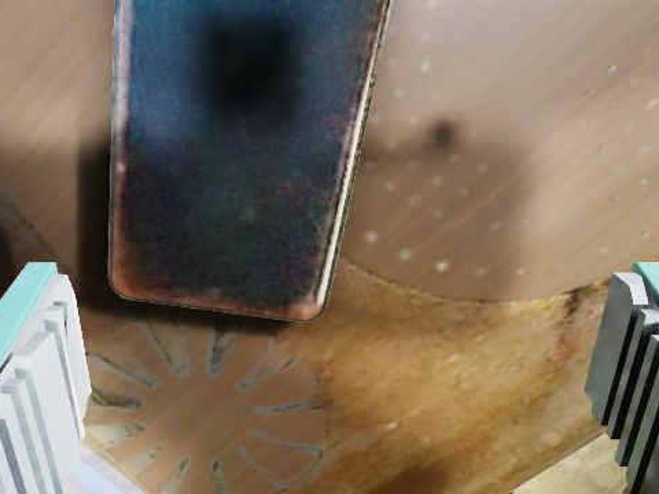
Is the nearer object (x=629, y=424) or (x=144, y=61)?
(x=629, y=424)

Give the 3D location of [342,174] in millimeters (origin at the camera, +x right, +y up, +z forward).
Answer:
(4, 22, 217)

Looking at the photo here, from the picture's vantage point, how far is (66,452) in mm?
99

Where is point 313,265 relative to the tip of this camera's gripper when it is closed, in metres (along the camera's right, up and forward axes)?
(-0.007, 0.007, 0.121)

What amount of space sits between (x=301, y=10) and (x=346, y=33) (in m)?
0.014

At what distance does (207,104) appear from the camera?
0.205m

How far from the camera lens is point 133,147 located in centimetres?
21.1

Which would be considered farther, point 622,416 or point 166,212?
point 166,212

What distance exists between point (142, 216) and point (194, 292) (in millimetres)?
32

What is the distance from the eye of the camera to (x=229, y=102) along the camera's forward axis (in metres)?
0.204

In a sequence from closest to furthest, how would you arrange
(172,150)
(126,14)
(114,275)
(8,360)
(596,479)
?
(8,360) < (126,14) < (172,150) < (114,275) < (596,479)

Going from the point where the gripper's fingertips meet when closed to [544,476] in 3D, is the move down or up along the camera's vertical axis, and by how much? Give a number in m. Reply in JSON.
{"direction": "down", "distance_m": 0.427}

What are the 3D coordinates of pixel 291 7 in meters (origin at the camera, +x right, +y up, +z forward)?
(-0.010, 0.064, 0.191)

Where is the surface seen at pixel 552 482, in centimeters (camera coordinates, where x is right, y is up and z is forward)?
(42.9, -45.3, 140.1)

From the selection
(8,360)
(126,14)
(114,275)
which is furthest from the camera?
(114,275)

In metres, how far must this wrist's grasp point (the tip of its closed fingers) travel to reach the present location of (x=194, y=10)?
0.116

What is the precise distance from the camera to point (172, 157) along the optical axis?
21.2 cm

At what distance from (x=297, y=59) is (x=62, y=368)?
0.407 ft

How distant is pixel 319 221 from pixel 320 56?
52 mm

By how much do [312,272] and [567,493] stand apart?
4.454 ft

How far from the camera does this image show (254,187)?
218 mm

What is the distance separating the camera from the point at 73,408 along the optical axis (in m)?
0.102

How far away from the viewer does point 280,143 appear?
0.693ft

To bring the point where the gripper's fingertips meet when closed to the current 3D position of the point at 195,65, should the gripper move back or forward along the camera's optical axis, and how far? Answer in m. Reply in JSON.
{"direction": "forward", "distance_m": 0.087}

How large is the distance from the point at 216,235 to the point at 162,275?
0.024m

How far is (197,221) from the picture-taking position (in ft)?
0.734
